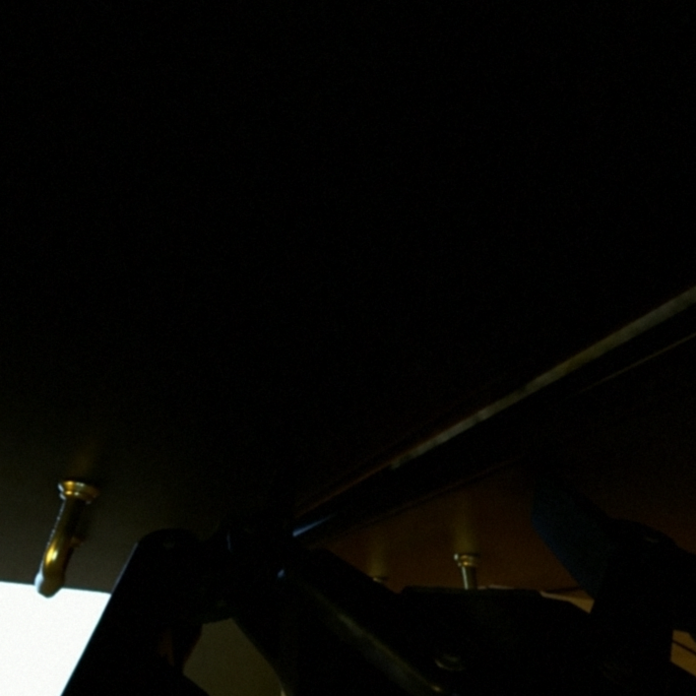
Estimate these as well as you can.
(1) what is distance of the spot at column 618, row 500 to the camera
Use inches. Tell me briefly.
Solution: That's 6.7 inches.
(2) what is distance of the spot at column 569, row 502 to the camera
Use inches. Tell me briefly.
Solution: That's 5.1 inches.
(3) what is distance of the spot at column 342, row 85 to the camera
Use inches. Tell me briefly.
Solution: That's 2.2 inches.
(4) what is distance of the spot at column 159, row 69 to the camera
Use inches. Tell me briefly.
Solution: That's 2.2 inches.
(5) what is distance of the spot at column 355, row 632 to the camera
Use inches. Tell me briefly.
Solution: That's 2.7 inches.
